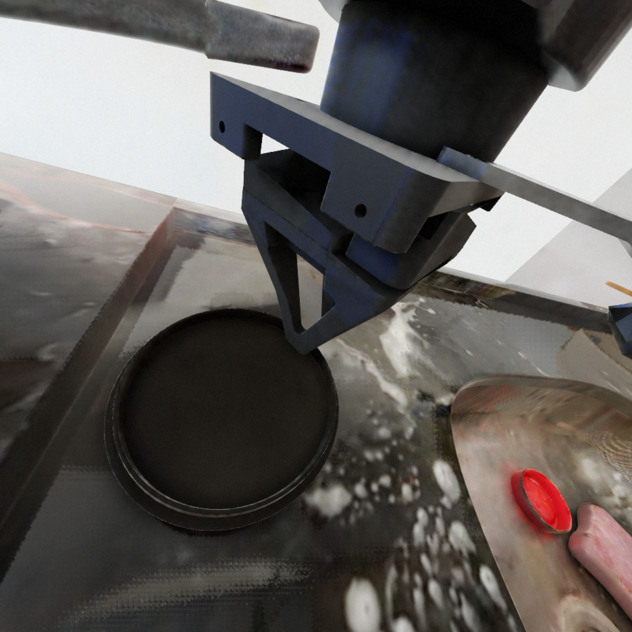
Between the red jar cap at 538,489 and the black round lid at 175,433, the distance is 0.399 metres.
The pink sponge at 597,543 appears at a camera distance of 0.247 metres.
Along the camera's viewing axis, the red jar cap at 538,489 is 0.287 metres out.
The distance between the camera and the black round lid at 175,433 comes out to 0.097 metres.
